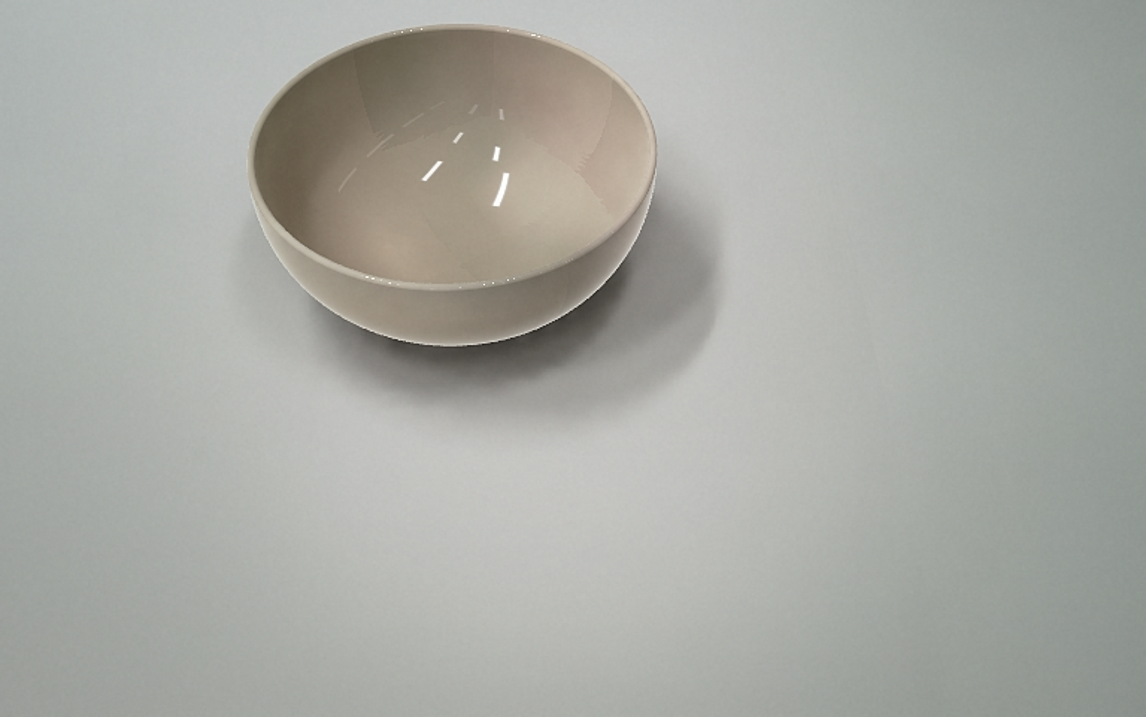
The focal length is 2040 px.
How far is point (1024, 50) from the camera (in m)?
0.901
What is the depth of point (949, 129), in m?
0.863
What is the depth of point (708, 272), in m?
0.803
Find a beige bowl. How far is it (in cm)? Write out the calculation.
Position in the image: (496, 179)
Edges: (249, 185), (653, 185)
Size in the image = 653 - 249 = 404 px
Physical size: about 15.1 cm
Distance from the camera = focal length * physical size / size in the image = 2040 * 15.1 / 404 = 76.2 cm
